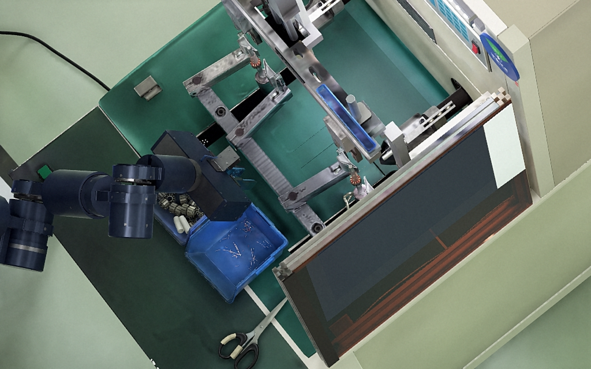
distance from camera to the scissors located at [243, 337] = 338 centimetres
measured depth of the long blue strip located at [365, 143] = 297 centimetres
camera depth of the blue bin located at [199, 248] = 343 centimetres
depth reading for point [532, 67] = 291 centimetres
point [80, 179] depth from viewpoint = 316 centimetres
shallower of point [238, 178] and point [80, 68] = point [238, 178]
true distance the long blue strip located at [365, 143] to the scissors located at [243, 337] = 54 centimetres
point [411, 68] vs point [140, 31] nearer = point [411, 68]
